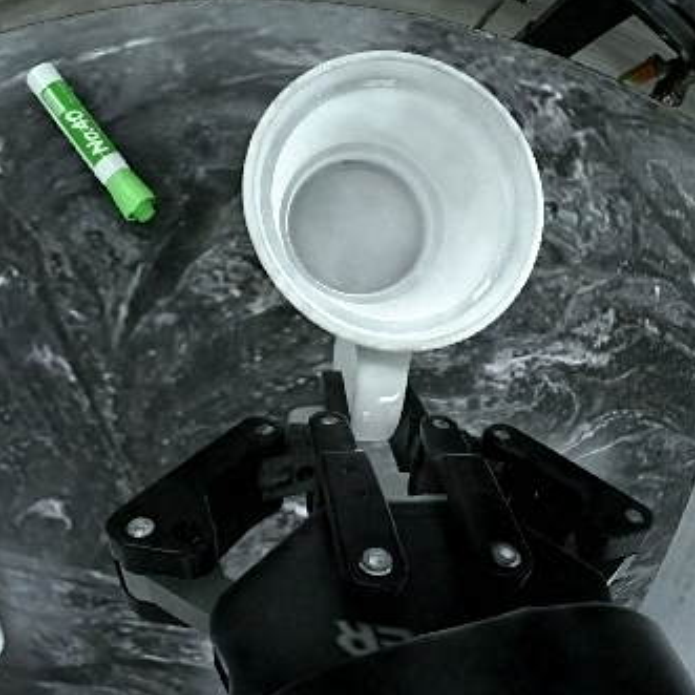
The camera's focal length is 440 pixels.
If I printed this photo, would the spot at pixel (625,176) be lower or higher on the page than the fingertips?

higher

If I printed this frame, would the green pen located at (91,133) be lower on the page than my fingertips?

no

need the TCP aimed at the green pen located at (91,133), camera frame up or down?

up

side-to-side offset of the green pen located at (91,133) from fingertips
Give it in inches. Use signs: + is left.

5.2

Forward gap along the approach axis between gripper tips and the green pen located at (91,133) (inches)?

2.8

